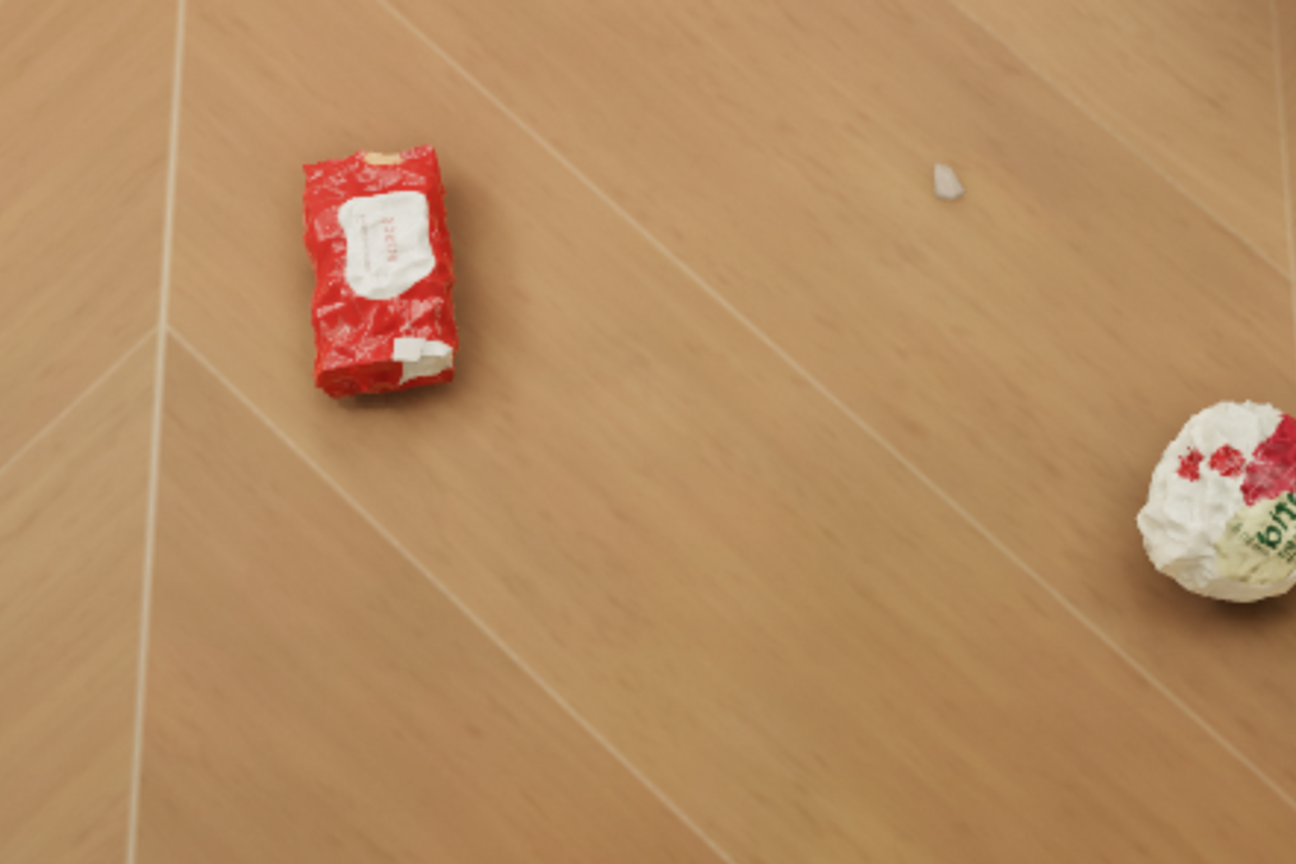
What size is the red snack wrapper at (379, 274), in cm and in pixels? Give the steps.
True size ≈ 8.6 cm
Edge pixels: (372, 153), (387, 390)
Size in the image = √((387 - 372)² + (390 - 153)²) = 237 px
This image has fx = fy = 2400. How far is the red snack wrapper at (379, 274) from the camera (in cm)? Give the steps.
Depth = focal length · true size / size in the image = 2400 · 8.6 / 237 = 87.1 cm
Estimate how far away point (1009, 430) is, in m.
0.830
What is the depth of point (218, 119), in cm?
87.5
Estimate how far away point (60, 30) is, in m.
0.887
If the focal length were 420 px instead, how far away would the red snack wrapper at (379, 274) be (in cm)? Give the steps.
Depth = focal length · true size / size in the image = 420 · 8.6 / 237 = 15.2 cm
